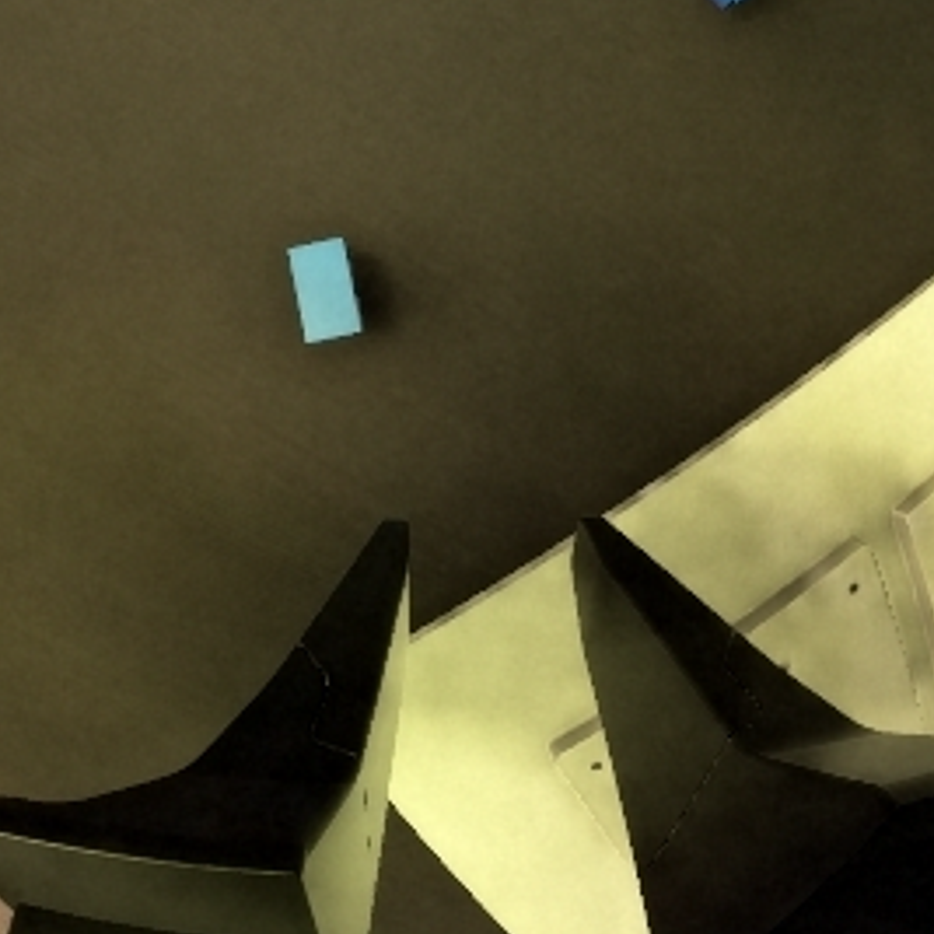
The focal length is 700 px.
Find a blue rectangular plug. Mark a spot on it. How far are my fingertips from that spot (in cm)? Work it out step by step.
Where the fingertips would meet: pixel (491, 544), depth ~ 11.2 cm
Blue rectangular plug: pixel (330, 313), depth ~ 14.6 cm
Ahead = object depth - fingertip depth = 14.6 - 11.2 = 3.4 cm
Right of the fingertips ~ -3.0 cm
Down from the fingertips ~ -4.5 cm
Straight-line distance = sqrt(ahead**2 + right**2 + down**2) = sqrt(3.4**2 + (-3.0)**2 + (-4.5)**2) = 6.4 cm
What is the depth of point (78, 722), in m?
0.19
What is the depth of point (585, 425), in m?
0.18
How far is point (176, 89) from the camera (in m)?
0.16
